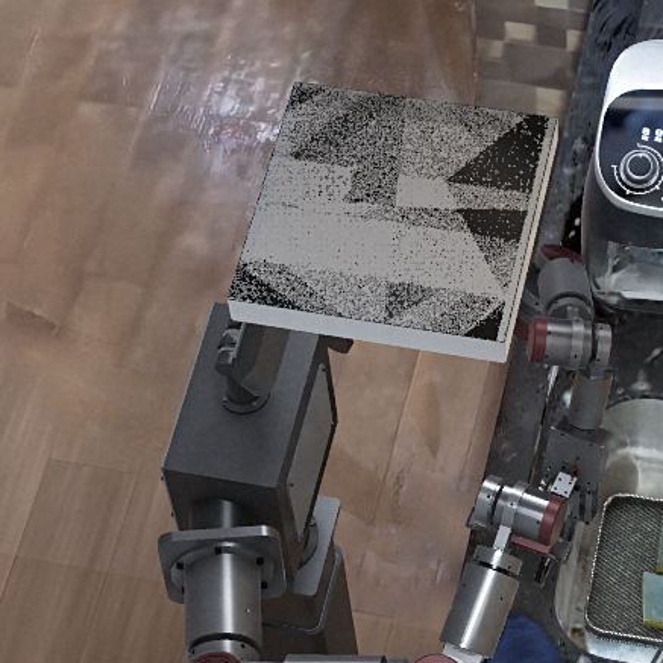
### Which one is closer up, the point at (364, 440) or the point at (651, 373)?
point at (651, 373)

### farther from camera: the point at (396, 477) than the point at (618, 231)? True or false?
True

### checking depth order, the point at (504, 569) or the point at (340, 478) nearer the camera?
point at (504, 569)

